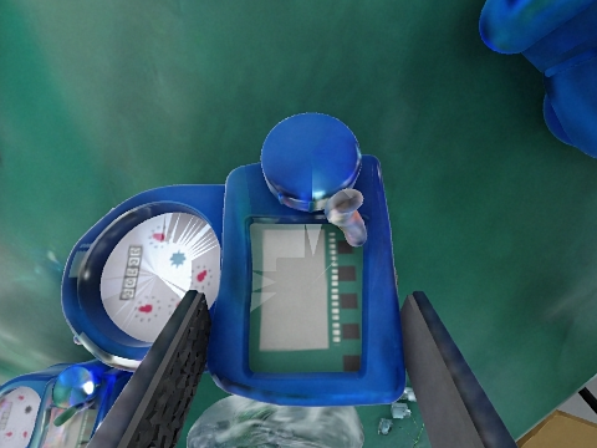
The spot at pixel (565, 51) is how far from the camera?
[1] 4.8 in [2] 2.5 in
[1] 4.8 in
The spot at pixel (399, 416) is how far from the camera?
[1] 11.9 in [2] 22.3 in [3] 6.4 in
[1] 11.9 in
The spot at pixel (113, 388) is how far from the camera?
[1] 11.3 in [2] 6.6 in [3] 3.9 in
[1] 11.3 in
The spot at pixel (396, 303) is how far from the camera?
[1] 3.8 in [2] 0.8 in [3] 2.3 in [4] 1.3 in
[1] 3.8 in
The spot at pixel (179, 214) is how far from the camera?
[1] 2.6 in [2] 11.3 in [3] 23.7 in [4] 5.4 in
[4] 5.4 in
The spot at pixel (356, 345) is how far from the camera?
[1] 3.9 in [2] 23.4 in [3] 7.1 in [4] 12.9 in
[1] 3.9 in
